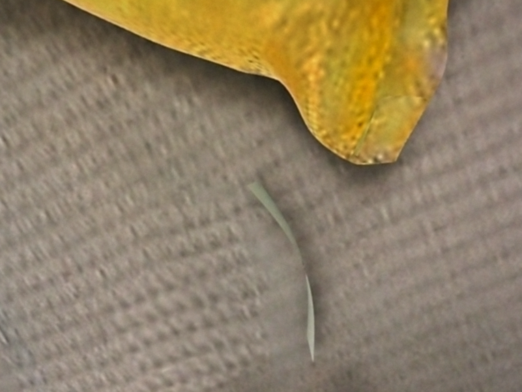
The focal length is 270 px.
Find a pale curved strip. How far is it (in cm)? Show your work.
Pixel: (271, 204)
Edges: (252, 183), (298, 248)
Size in the image = sqrt((298 - 252)^2 + (248 - 183)^2) = 80 px
True size ≈ 3.2 cm
Depth = focal length * true size / size in the image = 270 * 3.2 / 80 = 10.8 cm
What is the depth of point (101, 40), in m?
0.106
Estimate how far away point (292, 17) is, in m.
0.065
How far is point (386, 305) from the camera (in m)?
0.122
